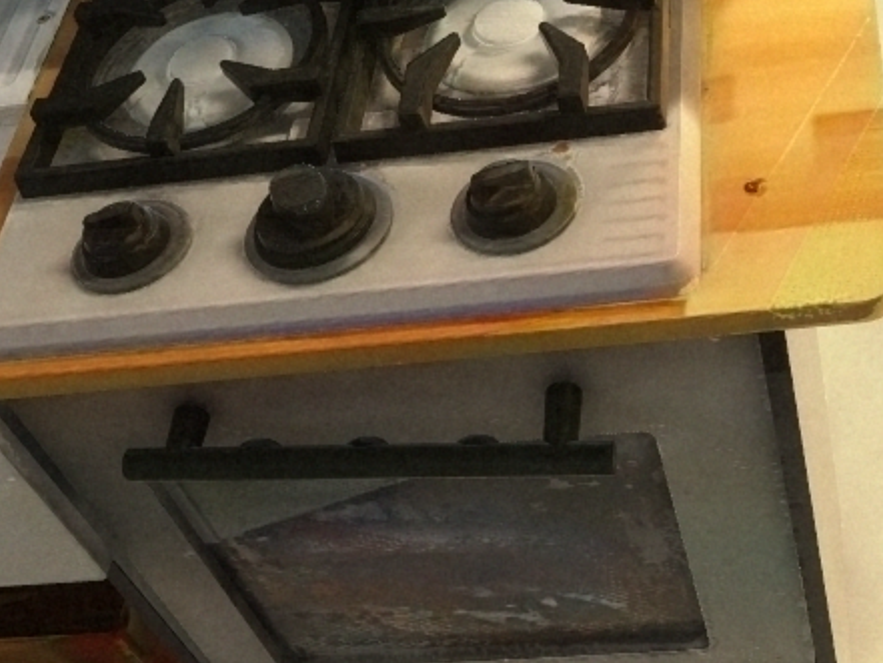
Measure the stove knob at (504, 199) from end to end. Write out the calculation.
Actual size: about 3.5 cm
Edges: (464, 199), (556, 199)
Size in pixels = 556 - 464 = 92 px
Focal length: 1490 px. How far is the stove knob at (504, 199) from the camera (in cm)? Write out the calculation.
Distance from the camera = focal length * actual size / size in pixels = 1490 * 3.5 / 92 = 56.7 cm
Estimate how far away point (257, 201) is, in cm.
60.9
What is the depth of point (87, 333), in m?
0.584
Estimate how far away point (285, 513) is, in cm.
71.1
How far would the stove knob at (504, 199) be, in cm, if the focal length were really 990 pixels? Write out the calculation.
Distance from the camera = focal length * actual size / size in pixels = 990 * 3.5 / 92 = 37.7 cm
